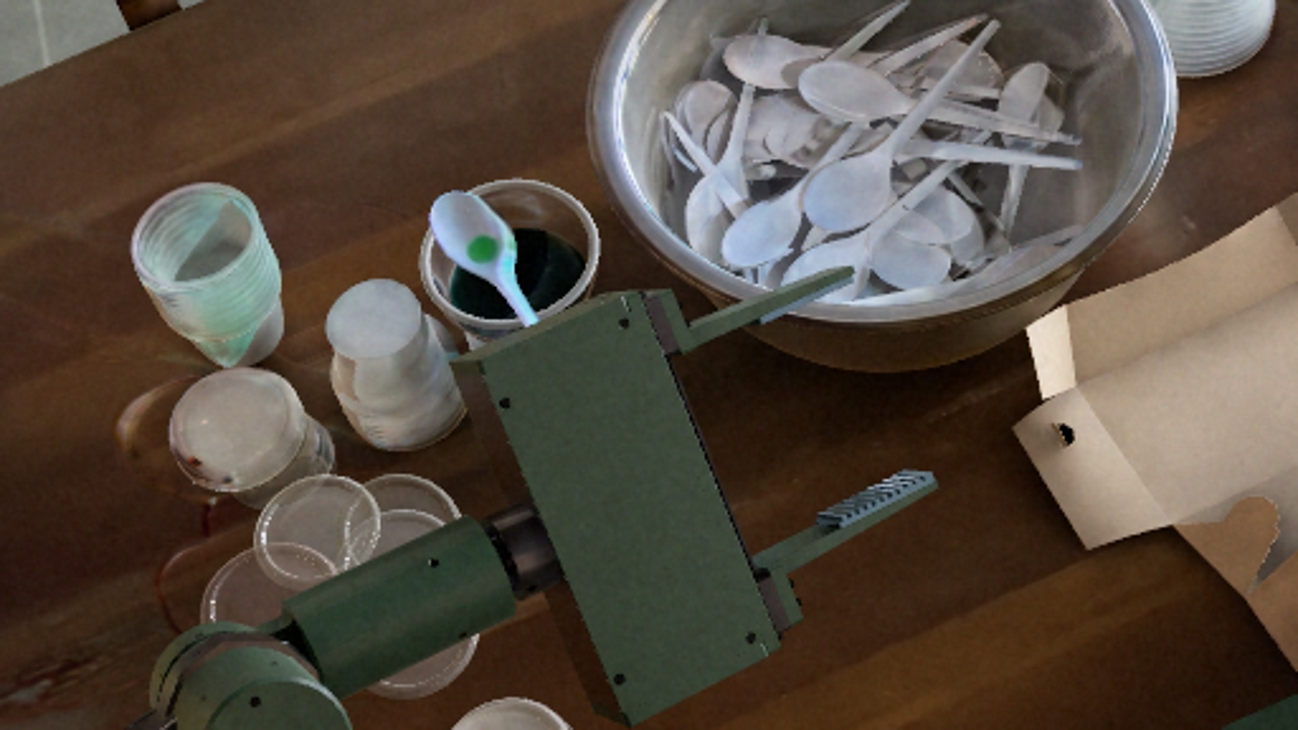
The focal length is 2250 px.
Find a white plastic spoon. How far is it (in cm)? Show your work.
Position in the image: (936, 150)
Edges: (903, 147), (1082, 161)
Span in pixels = sqrt((1082 - 903)^2 + (161 - 147)^2) = 180 px
True span ≈ 9.7 cm
Distance from the camera = focal length * true span / span in pixels = 2250 * 9.7 / 180 = 121.2 cm
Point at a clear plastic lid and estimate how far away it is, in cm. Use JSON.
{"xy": [308, 518], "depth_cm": 121.0}
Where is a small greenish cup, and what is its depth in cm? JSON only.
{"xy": [214, 229], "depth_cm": 124.0}
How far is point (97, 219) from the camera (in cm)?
134.5
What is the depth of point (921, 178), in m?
1.24
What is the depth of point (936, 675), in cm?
111.8
